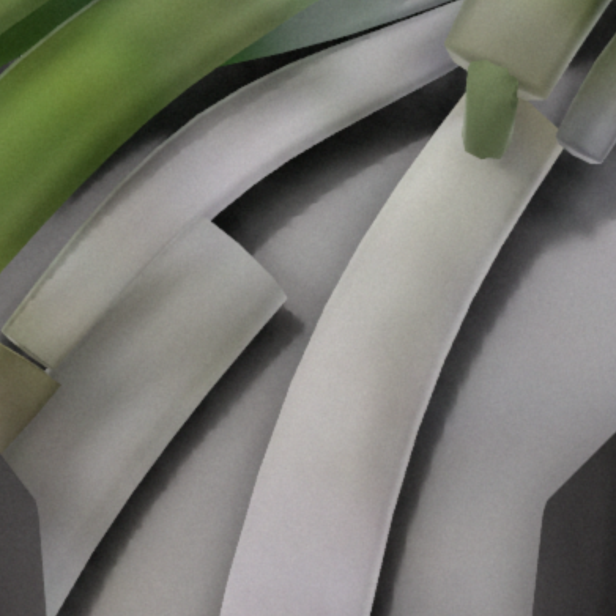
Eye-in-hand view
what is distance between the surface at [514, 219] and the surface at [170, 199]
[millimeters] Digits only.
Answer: 32
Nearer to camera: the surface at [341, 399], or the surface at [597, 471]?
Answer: surface at [597, 471]
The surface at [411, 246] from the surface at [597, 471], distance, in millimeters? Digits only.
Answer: 38
